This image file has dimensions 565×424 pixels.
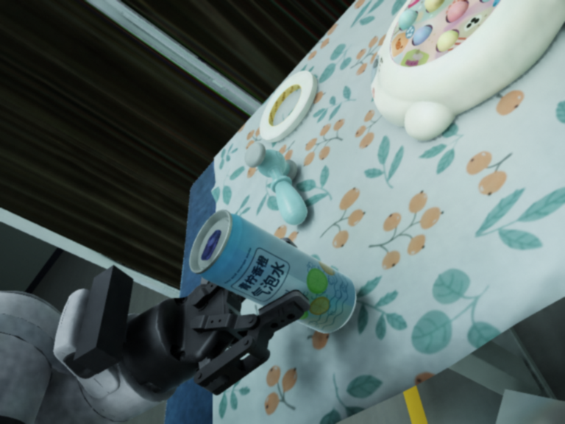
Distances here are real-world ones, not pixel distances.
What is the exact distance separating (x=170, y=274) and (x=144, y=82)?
0.45 m

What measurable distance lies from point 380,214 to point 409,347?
151 millimetres

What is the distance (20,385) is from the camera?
0.39 meters

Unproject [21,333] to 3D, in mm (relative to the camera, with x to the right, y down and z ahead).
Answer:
(-223, 104, 414)

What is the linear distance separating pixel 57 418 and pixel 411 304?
333mm

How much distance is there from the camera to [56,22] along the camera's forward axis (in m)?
1.01

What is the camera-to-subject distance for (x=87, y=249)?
105.6 centimetres

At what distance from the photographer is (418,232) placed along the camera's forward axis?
43.5 cm

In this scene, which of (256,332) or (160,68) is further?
(160,68)

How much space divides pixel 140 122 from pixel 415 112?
2.586 feet

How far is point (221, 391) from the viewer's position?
0.39 metres

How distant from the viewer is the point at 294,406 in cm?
45.3

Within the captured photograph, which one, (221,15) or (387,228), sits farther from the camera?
(221,15)

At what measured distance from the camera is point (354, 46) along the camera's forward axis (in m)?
0.71

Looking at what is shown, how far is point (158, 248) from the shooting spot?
114.6cm

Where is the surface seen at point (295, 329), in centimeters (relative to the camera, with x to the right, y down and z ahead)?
(1.3, 12.3, 50.6)

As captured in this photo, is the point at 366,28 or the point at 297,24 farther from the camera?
the point at 297,24
